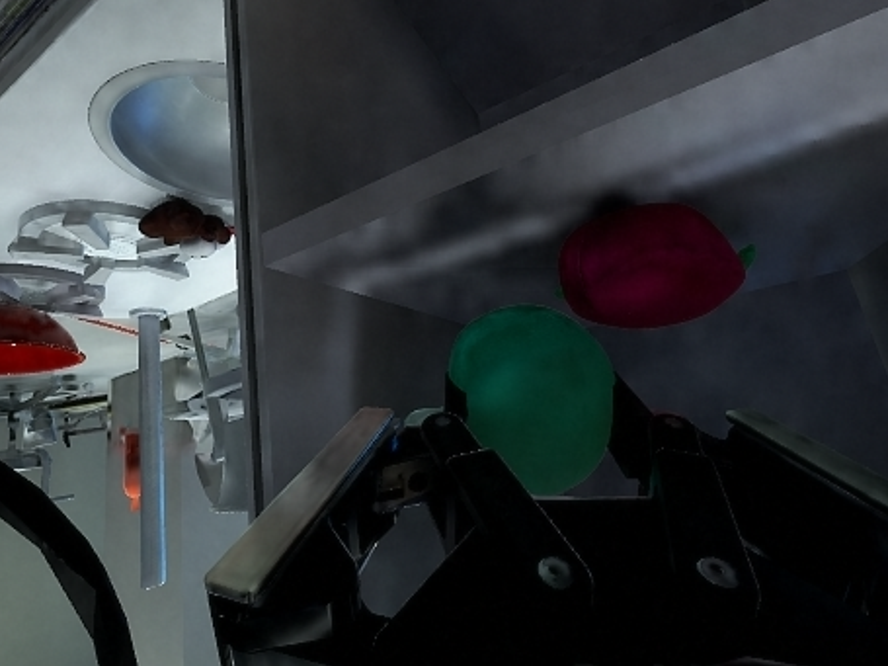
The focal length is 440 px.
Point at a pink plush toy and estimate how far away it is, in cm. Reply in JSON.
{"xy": [633, 245], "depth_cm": 12.6}
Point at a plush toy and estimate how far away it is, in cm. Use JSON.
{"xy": [203, 233], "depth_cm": 37.8}
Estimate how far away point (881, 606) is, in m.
0.076
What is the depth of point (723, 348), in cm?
33.0
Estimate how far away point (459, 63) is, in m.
0.384
